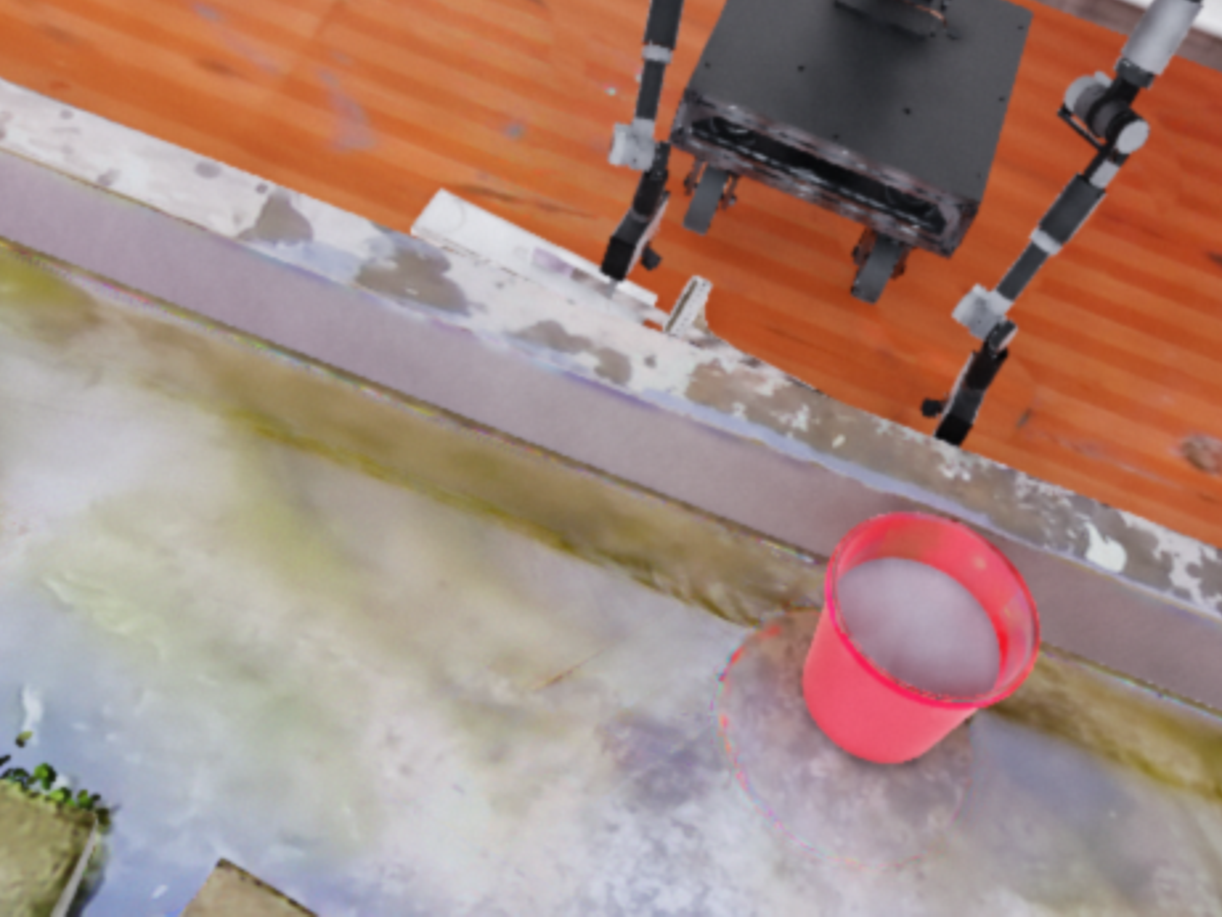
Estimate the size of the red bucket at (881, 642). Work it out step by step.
Real span ≈ 35.3 cm
Opposite edges: (805, 696), (1008, 559)
Apparent span = √((1008 - 805)² + (696 - 559)²) = 245 px
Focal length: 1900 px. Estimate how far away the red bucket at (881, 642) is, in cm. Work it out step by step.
Distance = focal length · real span / apparent span = 1900 · 35.3 / 245 = 273.8 cm
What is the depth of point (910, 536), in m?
2.75
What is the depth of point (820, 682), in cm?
270.9
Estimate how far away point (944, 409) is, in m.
3.00
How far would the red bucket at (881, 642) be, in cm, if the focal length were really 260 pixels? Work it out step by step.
Distance = focal length · real span / apparent span = 260 · 35.3 / 245 = 37.5 cm
